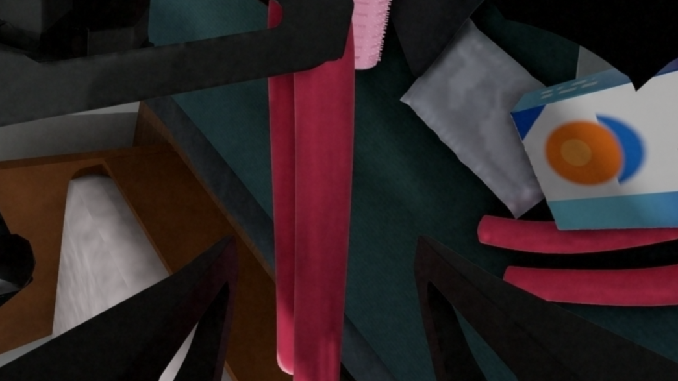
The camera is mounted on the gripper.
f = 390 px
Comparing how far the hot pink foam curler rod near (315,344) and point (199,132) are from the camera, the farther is point (199,132).
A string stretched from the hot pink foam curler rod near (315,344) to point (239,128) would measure 26 centimeters.
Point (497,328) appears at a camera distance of 8 centimeters.
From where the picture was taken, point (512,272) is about 20 centimeters away.
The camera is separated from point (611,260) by 19 centimeters.
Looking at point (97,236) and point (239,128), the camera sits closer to point (239,128).
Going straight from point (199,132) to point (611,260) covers 35 centimeters.
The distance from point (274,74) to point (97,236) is 162 centimeters.
